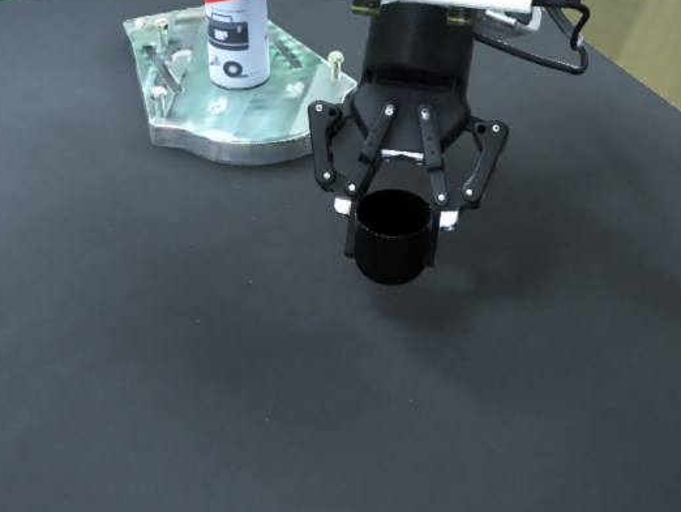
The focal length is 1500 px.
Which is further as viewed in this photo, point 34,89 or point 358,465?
point 34,89

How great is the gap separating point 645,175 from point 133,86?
1.515 feet

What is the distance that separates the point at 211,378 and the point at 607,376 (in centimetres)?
26.2

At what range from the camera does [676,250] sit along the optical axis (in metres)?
1.12

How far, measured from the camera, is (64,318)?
1.05m

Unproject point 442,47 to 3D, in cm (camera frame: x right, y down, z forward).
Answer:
(6.9, -14.0, 101.2)

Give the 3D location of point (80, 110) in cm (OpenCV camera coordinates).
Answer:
(-22.8, -12.7, 131.3)

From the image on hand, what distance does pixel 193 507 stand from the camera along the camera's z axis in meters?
0.89

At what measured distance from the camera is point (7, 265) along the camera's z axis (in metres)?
1.11

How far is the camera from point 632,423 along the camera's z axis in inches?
37.47

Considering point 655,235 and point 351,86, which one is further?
point 351,86

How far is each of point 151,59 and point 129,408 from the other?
1.633ft

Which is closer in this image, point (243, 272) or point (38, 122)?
point (243, 272)

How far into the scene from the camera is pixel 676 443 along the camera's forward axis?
93.6cm

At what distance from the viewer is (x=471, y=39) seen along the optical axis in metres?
1.03

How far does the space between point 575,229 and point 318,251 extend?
0.20 metres

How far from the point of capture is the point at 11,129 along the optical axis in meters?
1.28
